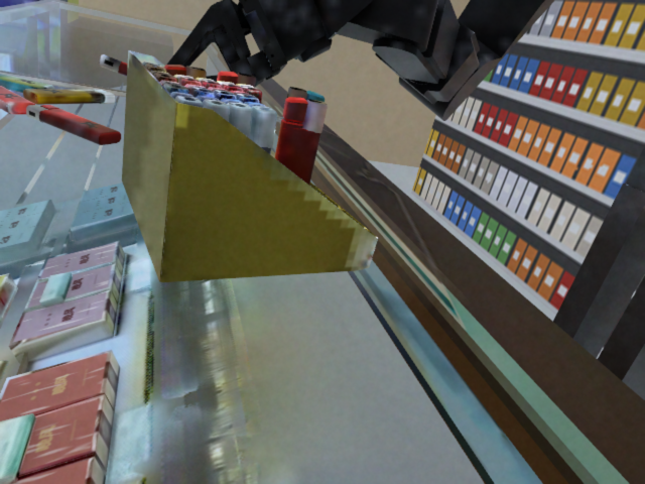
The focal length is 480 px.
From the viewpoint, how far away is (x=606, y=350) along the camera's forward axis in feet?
2.280

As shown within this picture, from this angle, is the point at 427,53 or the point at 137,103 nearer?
the point at 137,103

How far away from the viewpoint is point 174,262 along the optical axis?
21.8 cm

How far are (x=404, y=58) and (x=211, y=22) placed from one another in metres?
0.186

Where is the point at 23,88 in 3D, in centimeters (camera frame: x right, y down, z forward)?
(-28.0, -14.4, 44.8)

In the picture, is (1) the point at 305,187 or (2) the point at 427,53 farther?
(2) the point at 427,53

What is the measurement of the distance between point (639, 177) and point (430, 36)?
0.411 metres

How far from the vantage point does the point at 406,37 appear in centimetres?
41.9

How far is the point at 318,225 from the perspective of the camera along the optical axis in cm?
24.6

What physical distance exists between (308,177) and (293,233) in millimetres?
52

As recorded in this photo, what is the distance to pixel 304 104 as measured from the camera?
260 millimetres

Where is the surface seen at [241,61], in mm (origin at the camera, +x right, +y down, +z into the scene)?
(-67, -149, 395)

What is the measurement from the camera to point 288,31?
40.3 centimetres

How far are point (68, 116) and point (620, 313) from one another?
2.618ft

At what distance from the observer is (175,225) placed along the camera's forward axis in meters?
0.209

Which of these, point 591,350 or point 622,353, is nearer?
point 622,353

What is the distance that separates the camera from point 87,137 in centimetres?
36.9
